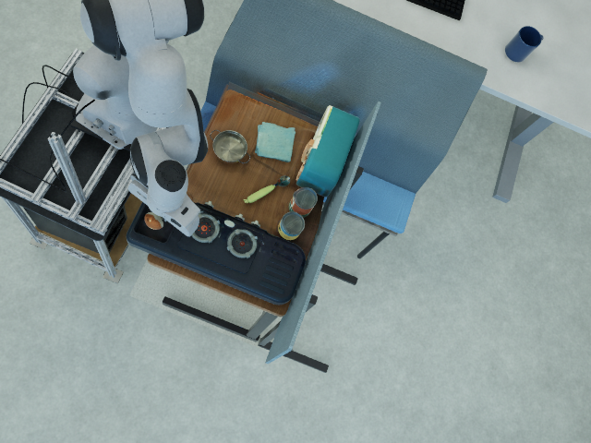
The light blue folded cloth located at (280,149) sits 176 centimeters from the camera.
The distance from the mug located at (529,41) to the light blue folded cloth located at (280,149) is 94 centimeters.
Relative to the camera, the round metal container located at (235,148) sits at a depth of 174 centimeters.
